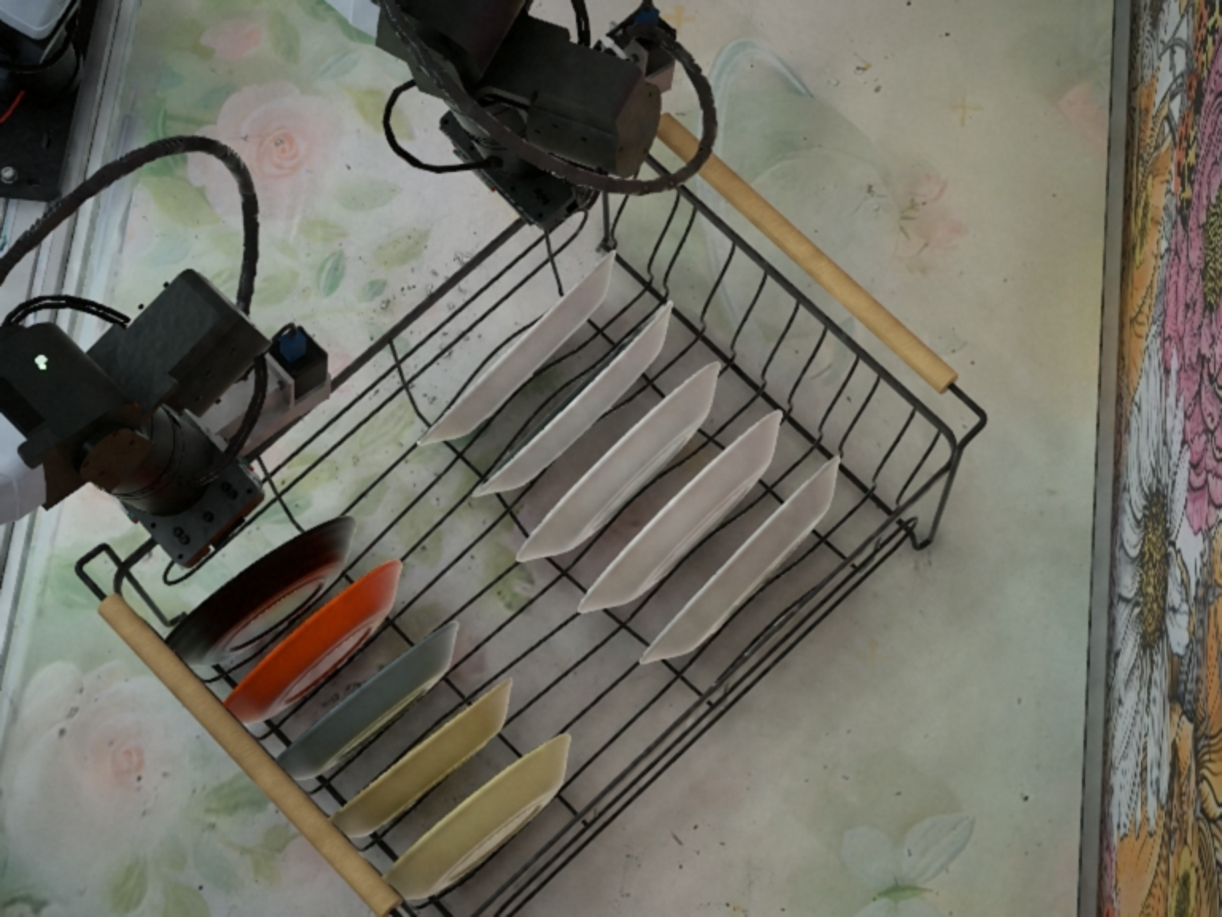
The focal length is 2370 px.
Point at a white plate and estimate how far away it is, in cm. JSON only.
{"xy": [463, 419], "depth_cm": 149.2}
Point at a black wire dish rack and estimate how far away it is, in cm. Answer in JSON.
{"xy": [217, 717], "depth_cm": 136.0}
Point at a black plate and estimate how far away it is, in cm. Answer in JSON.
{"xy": [261, 588], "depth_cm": 143.4}
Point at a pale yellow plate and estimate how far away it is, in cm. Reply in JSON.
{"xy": [406, 776], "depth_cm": 138.9}
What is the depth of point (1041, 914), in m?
1.495
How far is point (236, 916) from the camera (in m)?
1.510
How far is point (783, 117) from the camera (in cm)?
169.7
